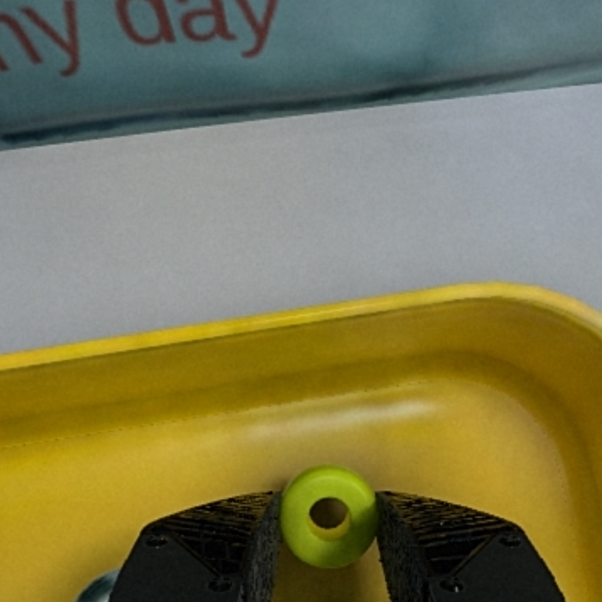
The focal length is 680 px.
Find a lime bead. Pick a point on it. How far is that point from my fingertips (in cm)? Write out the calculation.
Where the fingertips would meet: at (328, 507), depth ~ 19.7 cm
Lime bead: at (343, 486), depth ~ 18.2 cm
Ahead = object depth - fingertip depth = 18.2 - 19.7 = -1.5 cm
Right of the fingertips ~ 0.4 cm
Down from the fingertips ~ -0.8 cm
Total distance = sqrt(ahead**2 + right**2 + down**2) = sqrt((-1.5)**2 + 0.4**2 + (-0.8)**2) = 1.7 cm
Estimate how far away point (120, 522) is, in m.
0.218
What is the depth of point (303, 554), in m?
0.181
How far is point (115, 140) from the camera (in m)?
0.244
